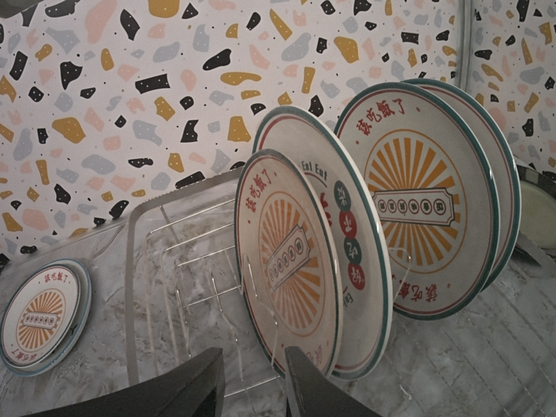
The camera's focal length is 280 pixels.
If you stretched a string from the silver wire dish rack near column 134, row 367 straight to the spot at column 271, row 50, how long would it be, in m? About 0.457 m
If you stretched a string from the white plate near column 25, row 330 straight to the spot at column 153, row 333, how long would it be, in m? About 0.230 m
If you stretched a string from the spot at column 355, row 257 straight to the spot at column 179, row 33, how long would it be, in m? About 0.397 m
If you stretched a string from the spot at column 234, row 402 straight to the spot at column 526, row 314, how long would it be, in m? About 0.326 m
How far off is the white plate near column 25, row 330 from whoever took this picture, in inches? About 10.4 in
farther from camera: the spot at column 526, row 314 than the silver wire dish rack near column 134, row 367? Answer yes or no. Yes
